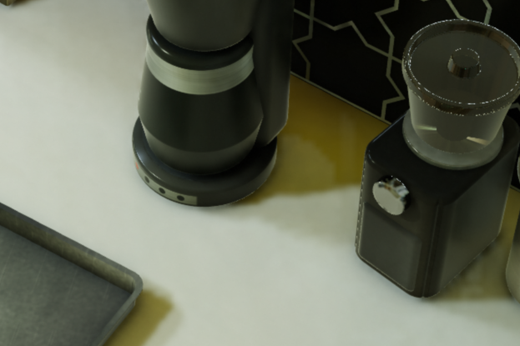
The estimated depth of the coffee grinder from the camera is 160 cm.
The longest measurement of the coffee grinder is around 30 cm.
